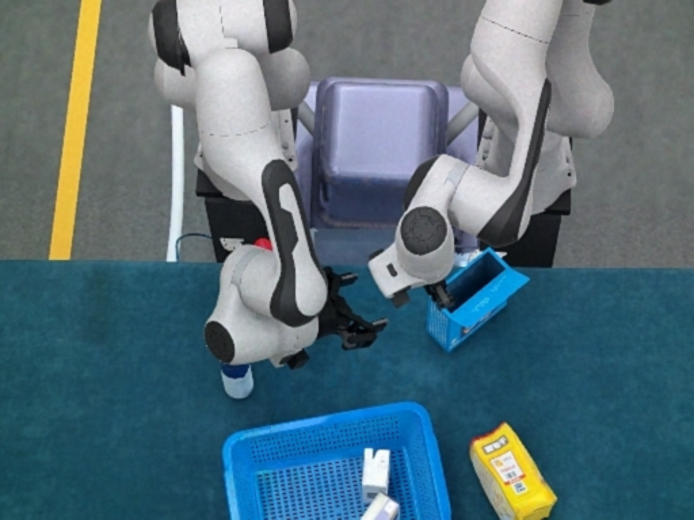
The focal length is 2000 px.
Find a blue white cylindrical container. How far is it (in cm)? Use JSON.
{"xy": [244, 386], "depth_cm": 340.4}
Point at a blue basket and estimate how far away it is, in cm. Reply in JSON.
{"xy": [416, 416], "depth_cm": 332.9}
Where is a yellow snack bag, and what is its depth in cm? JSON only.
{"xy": [525, 500], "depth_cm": 326.6}
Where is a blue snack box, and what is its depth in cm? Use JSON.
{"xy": [472, 298], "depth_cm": 334.4}
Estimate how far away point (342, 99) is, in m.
3.647
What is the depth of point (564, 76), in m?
3.193
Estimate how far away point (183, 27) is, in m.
2.935
